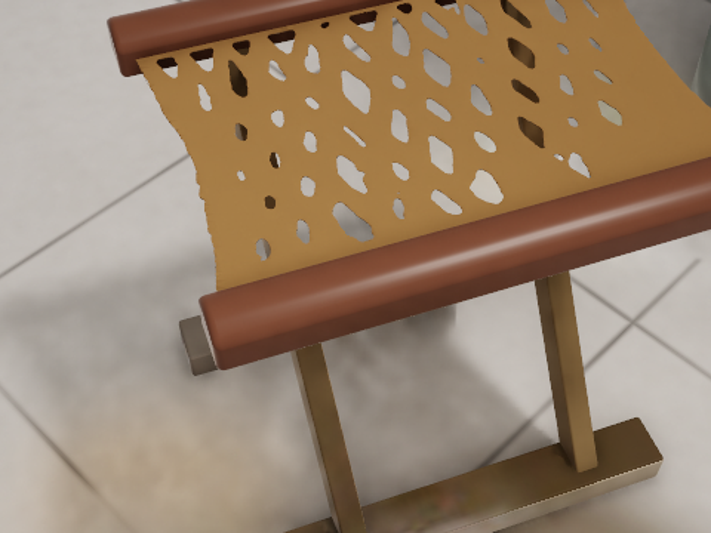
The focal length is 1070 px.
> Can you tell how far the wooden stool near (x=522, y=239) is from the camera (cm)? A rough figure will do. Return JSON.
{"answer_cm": 50}
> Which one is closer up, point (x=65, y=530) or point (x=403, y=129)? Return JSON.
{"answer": "point (x=65, y=530)"}
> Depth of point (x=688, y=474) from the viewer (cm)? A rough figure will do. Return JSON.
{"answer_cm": 79}
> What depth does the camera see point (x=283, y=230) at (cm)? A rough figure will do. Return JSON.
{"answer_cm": 53}
